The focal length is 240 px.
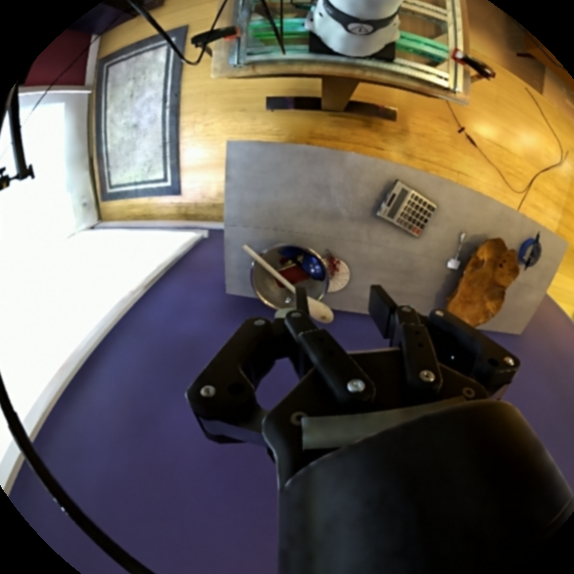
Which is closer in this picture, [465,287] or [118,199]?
[465,287]

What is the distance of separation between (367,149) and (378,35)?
0.938 meters

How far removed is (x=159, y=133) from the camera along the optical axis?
1121 mm

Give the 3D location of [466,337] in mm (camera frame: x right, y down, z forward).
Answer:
(85, 23, 91)

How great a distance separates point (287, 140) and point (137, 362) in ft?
3.898

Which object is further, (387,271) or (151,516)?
(387,271)

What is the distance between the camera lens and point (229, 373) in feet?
0.264

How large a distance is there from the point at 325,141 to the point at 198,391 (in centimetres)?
131.1

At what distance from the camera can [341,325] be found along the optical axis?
0.697 meters

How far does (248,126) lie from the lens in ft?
3.572

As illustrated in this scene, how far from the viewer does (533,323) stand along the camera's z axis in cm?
74.5

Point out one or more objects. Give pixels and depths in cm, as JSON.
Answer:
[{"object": "white round coaster", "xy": [339, 282], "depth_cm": 65.8}, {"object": "door mat", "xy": [152, 68], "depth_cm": 87.9}, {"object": "wooden spoon", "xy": [319, 315], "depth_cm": 63.2}, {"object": "brown wooden tray", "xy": [491, 281], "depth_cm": 56.8}, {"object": "grey calculator", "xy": [414, 209], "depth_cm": 51.4}]

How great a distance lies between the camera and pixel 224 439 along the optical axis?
0.076 metres

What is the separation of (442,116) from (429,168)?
328mm

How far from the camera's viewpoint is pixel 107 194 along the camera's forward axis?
1349 mm

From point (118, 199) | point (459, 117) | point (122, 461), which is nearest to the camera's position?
point (122, 461)

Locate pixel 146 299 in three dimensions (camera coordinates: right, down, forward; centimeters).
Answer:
(-48.3, 4.0, 73.8)

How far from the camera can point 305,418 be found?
6.1 centimetres
